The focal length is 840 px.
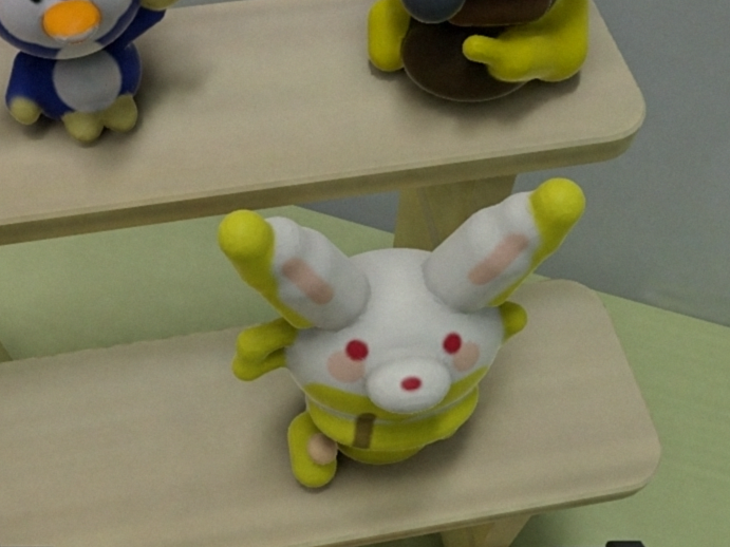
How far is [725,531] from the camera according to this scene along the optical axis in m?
0.28

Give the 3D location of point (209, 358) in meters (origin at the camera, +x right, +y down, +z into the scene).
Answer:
(-0.035, 0.019, 0.190)

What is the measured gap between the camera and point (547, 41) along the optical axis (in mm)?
154

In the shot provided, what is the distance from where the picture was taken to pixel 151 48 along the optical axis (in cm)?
17.0

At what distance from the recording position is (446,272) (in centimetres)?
13.7

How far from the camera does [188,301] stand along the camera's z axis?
1.012ft

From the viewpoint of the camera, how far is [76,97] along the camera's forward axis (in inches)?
5.98

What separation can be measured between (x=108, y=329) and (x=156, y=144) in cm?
16.0

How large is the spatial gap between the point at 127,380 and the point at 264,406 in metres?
0.03

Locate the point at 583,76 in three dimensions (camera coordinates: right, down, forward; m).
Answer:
(0.044, -0.040, 0.170)

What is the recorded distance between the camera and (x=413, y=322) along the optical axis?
138mm

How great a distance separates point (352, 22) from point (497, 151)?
44mm

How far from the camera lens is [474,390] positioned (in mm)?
158

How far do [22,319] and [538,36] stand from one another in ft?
0.73

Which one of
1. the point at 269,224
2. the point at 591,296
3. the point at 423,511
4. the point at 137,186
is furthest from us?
the point at 591,296

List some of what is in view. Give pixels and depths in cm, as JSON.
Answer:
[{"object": "yellow figurine", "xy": [486, 22], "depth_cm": 14.9}]

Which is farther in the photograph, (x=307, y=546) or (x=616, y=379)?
(x=616, y=379)

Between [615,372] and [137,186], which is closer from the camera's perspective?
[137,186]
